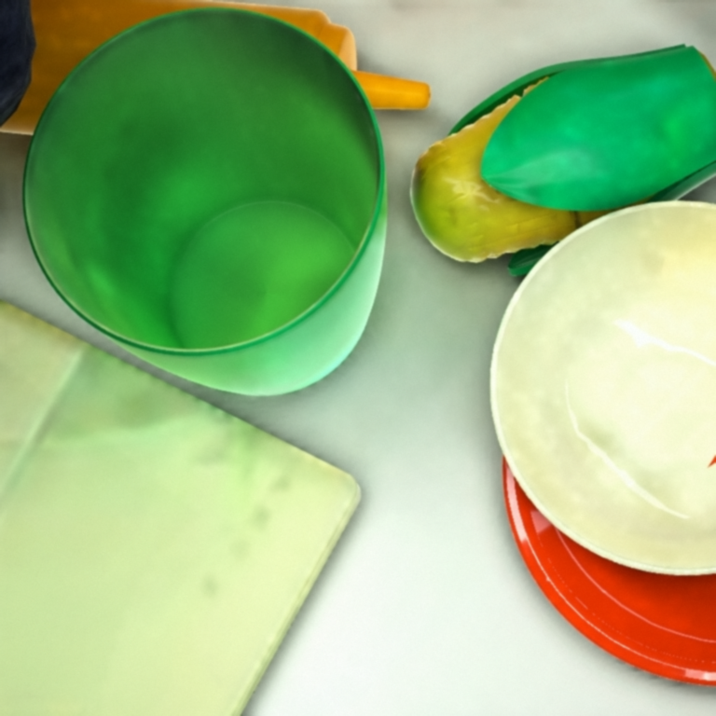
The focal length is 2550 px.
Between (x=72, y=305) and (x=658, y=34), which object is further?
(x=658, y=34)

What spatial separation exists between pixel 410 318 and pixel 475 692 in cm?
9.0

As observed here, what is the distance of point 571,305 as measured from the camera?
573mm

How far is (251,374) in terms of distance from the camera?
54.5 cm

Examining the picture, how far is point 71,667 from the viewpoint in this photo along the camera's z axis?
578 millimetres

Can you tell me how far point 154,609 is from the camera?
58.0 centimetres

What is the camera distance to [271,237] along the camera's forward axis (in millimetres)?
608

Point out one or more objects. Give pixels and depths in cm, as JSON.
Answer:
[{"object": "green cup", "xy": [236, 151], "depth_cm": 59.4}]

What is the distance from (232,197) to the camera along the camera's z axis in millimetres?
609

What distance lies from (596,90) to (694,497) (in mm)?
94

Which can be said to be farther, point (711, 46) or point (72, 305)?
point (711, 46)

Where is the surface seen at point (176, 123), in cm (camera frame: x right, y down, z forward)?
(-4.1, -5.3, 57.9)

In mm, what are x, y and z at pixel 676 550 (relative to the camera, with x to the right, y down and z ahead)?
(69, 42, 557)

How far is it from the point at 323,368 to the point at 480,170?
57 millimetres

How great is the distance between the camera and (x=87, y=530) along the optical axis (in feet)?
1.924

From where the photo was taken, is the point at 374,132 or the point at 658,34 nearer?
the point at 374,132

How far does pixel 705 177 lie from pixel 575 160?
0.035m

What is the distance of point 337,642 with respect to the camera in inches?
22.82
